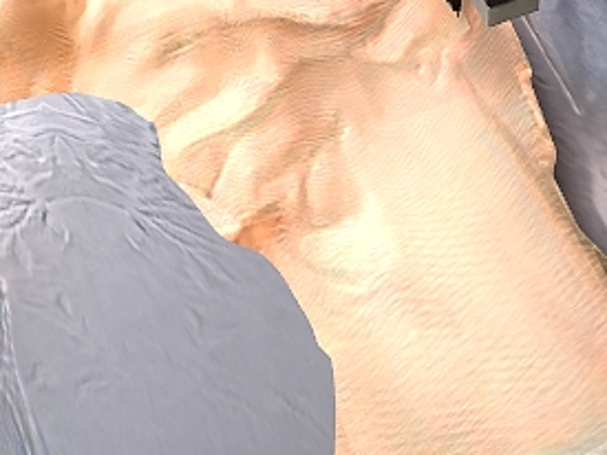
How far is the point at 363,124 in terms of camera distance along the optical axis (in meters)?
1.005

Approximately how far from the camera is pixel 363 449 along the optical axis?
35.59 inches

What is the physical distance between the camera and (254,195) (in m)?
0.986

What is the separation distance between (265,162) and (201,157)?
0.036m

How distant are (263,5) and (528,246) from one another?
8.72 inches

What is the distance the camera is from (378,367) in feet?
3.042

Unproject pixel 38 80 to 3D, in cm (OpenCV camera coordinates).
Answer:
(-15.3, -8.5, 104.5)

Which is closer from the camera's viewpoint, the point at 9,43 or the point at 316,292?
the point at 316,292

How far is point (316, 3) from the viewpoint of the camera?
3.433 ft

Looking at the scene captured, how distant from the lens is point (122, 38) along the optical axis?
3.449 feet

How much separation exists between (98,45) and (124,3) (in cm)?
3.2

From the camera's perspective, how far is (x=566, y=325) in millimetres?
927

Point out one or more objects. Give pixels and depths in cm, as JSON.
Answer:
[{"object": "pale orange cloth", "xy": [409, 122], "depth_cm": 100.5}]

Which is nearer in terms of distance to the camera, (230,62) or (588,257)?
(588,257)

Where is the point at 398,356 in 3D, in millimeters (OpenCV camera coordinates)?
(49, 67, 929)

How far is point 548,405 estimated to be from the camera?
904 mm

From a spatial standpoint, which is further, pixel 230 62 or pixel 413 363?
pixel 230 62

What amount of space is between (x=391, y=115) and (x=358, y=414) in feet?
0.609
